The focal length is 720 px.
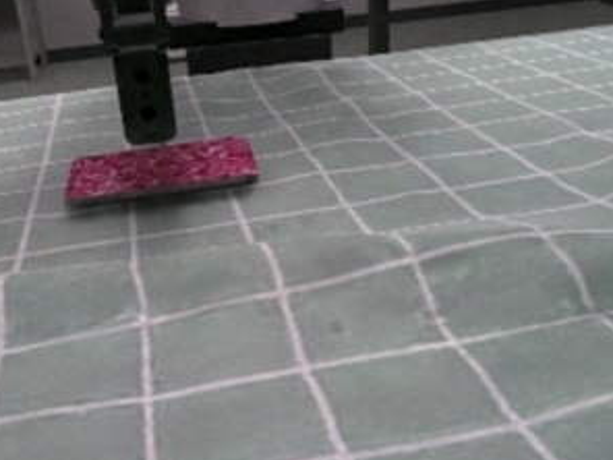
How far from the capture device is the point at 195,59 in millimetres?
669

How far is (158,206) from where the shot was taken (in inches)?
13.15

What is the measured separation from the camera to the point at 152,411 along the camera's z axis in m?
0.206

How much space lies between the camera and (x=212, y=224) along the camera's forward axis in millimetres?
313

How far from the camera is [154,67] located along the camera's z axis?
10.99 inches

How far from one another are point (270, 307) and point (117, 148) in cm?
20.2

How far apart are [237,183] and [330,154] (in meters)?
0.064

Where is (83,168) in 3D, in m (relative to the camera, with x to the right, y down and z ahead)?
(-0.113, -0.031, 0.357)

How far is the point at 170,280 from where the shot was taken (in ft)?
0.828

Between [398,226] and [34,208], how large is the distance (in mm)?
174

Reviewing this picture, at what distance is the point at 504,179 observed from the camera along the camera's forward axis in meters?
0.339

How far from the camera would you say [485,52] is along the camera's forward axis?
563 mm

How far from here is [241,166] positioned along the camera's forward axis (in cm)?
34.6

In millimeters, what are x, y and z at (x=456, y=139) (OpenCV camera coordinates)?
(80, -49, 391)

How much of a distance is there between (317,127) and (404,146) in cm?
5.6

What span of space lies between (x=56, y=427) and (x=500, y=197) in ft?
0.684

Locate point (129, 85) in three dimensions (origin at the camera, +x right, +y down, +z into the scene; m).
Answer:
(-0.071, -0.058, 0.280)
